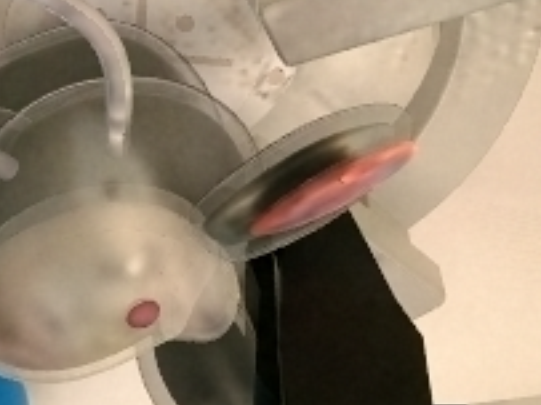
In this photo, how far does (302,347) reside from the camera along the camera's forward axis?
0.103 metres

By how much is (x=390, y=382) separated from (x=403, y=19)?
0.062 metres

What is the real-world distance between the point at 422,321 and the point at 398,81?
0.067m

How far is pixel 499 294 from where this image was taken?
0.726 feet

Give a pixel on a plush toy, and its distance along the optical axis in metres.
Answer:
(57, 211), 0.108 metres

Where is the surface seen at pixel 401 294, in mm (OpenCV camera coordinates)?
(23, 16, 183)

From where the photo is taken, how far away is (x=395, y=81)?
0.591 feet

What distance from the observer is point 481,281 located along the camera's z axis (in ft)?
0.716

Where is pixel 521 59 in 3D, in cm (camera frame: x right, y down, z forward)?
(4.0, -2.3, 16.8)

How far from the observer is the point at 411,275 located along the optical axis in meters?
0.181

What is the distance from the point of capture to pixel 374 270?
0.384 feet

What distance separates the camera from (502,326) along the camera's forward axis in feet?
0.750

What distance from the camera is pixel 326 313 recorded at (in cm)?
10.9
